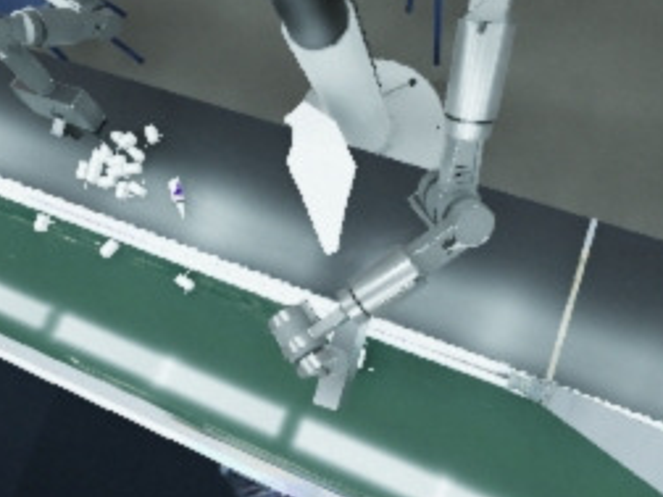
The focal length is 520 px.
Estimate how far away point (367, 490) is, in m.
1.06
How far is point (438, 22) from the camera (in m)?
1.79
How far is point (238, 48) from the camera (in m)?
2.17
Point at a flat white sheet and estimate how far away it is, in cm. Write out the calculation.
Position in the image: (330, 188)
Endpoints: (297, 185), (352, 162)
Size in the image = √((352 - 297)² + (185 - 162)²) = 60 px
Real size ≈ 13.6 cm
Depth = focal length × real size / size in the image = 520 × 13.6 / 60 = 117.9 cm
